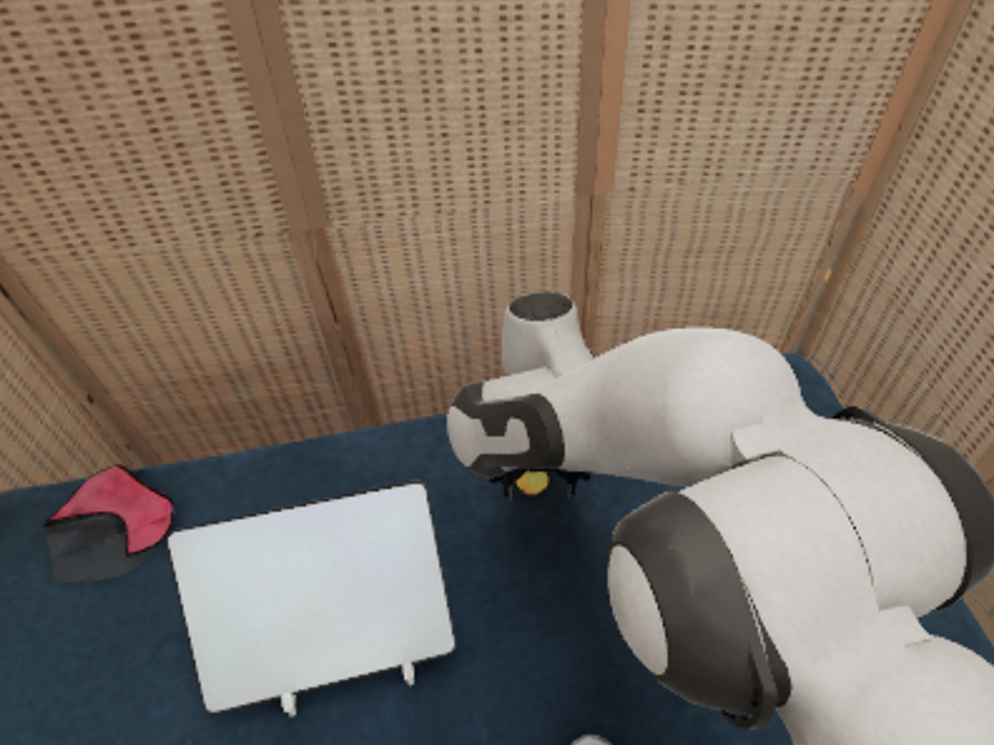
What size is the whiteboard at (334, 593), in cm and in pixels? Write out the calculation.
Real span ≈ 30.1 cm
Endpoints: (183, 624), (443, 571)
Span in the image = √((443 − 183)² + (624 − 571)²) = 265 px
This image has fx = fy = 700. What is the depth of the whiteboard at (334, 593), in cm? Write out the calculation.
Distance from the camera = focal length × real span ÷ span in the image = 700 × 30.1 ÷ 265 = 79.5 cm
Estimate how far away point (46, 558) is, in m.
0.968
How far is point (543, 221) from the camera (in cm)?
127.6
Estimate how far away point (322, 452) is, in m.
1.091
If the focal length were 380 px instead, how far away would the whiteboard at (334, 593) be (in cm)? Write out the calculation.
Distance from the camera = focal length × real span ÷ span in the image = 380 × 30.1 ÷ 265 = 43.2 cm
